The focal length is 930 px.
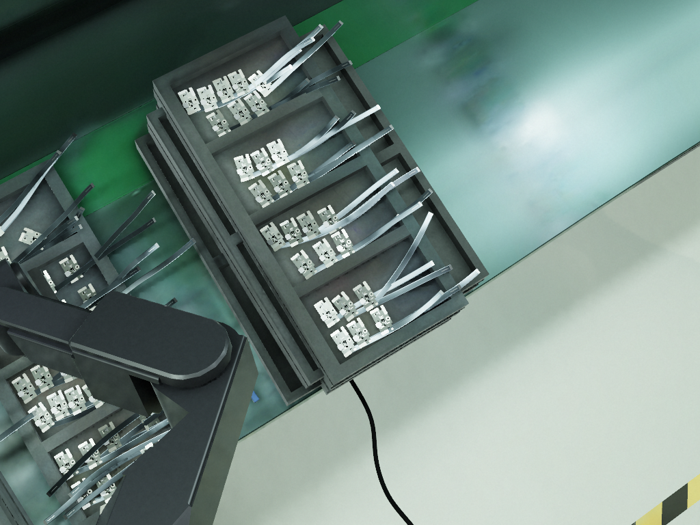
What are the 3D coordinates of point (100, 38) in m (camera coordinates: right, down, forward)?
(-0.385, -0.346, 1.443)

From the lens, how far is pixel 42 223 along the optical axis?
1337mm

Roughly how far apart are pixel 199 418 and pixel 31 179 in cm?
60.7

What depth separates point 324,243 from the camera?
4.166ft

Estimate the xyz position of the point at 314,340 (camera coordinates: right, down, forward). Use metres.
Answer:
(-0.047, 0.102, 1.223)

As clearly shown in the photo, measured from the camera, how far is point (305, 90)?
51.50 inches

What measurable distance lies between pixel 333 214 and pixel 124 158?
34.6 centimetres

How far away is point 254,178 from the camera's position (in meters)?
1.283

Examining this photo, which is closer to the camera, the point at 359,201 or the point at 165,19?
the point at 359,201

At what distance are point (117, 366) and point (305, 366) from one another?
0.367 meters

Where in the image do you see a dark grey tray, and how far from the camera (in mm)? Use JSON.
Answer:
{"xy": [88, 428], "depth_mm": 1276}

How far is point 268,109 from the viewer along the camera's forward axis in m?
1.310

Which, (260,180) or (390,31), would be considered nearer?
(260,180)

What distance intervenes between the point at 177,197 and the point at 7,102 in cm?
30.3

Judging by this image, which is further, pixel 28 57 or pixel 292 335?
pixel 28 57

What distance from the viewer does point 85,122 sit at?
4.600ft

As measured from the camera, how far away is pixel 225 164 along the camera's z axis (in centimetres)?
128.3

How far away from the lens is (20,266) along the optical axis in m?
1.104

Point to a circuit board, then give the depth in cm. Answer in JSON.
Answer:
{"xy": [275, 238], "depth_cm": 126.3}
